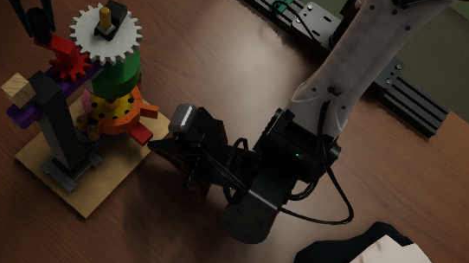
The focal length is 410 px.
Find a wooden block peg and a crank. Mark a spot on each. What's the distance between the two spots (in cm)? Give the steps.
Wooden block peg: pixel (20, 98), depth: about 36.1 cm
Crank: pixel (65, 50), depth: about 37.6 cm
Gap across the image: about 5.9 cm
Depth gap = 37.6 - 36.1 = 1.5 cm
Straight-line distance = sqrt(gap across the image^2 + depth gap^2) = sqrt(5.9^2 + 1.5^2) = 6.1 cm
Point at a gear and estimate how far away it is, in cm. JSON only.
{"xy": [92, 47], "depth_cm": 41.2}
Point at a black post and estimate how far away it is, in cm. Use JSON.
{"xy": [62, 149], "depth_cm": 48.7}
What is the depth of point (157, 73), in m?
0.671
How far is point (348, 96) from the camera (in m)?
0.393
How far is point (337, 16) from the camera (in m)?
1.720
